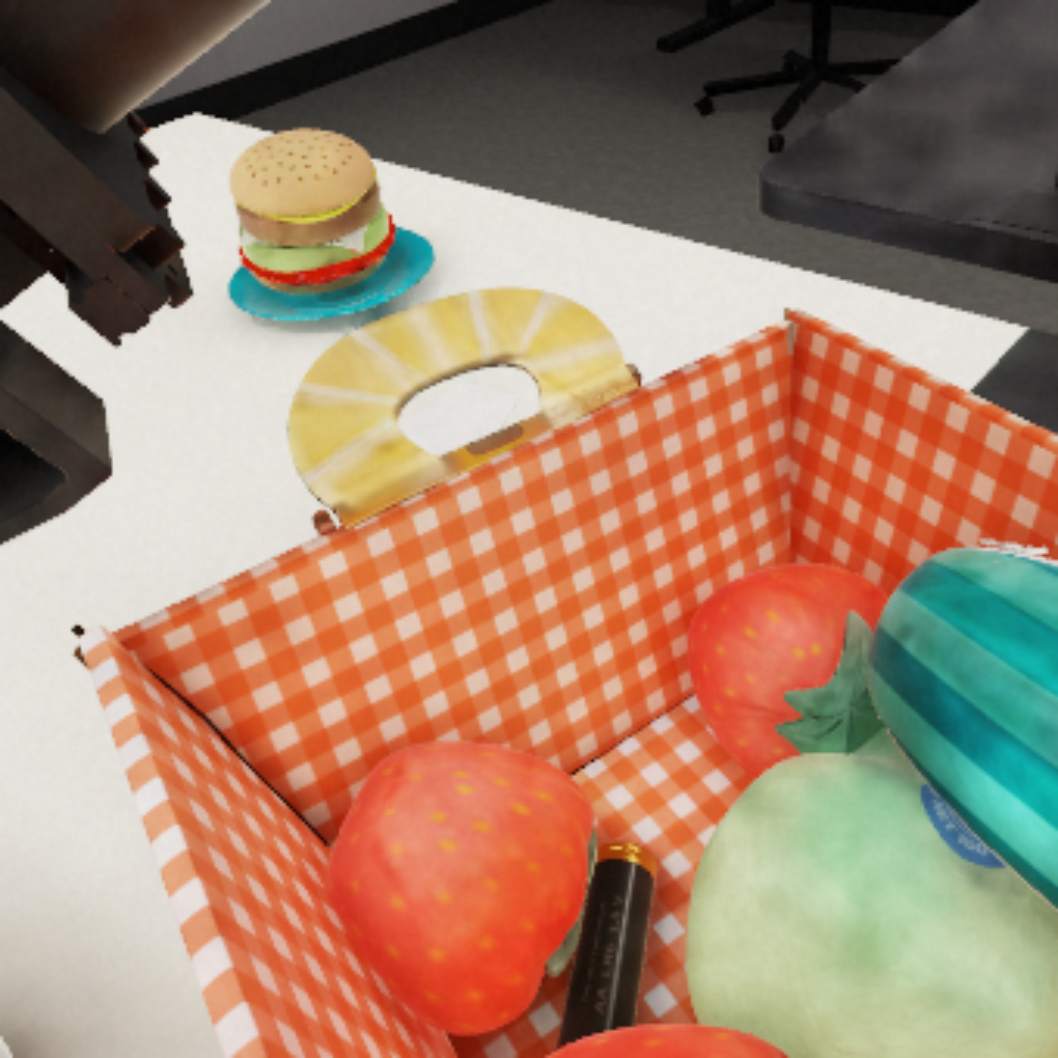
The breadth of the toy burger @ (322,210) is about 2.6 in.
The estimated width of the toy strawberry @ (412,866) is 1.9 in.
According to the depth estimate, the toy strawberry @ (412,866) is 7.6 in from the camera.
